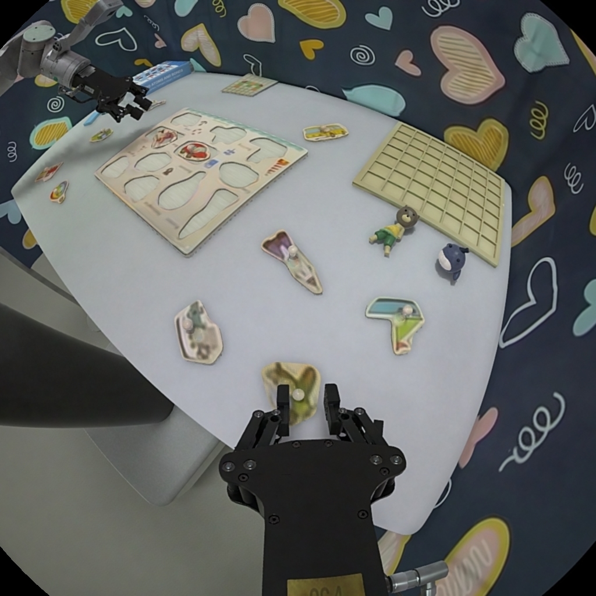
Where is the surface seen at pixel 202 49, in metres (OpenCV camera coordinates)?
(-0.223, -0.578, 0.402)

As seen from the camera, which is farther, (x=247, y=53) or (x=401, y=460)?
(x=247, y=53)

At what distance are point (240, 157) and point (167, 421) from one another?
68.0 centimetres

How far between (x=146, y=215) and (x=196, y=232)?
82mm

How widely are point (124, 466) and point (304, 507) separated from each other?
817 mm

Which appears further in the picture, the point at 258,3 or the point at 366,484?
the point at 258,3

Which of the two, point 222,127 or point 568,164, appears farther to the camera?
point 222,127

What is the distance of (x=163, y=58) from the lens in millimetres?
474

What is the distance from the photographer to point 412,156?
1.121 ft

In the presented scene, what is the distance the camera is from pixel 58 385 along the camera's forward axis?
0.252m

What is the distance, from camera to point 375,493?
4.12 inches

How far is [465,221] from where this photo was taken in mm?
297

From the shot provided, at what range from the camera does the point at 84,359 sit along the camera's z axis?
12.94 inches

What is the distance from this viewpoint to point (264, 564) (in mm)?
61

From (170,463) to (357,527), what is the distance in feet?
2.406

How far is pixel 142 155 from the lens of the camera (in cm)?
33.5

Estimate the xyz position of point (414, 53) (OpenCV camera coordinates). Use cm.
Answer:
(17.5, -36.7, 25.3)
